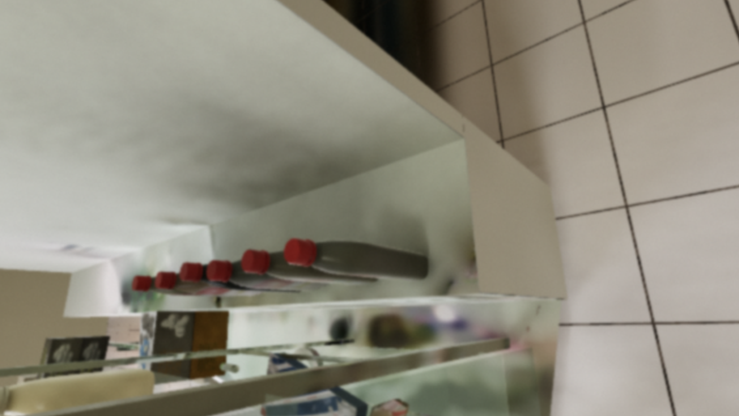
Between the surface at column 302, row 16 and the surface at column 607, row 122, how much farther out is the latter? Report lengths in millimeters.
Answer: about 660 millimeters
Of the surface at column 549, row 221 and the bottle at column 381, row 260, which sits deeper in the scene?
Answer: the surface at column 549, row 221
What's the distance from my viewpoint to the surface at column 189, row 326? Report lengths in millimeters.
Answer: about 1145 millimeters
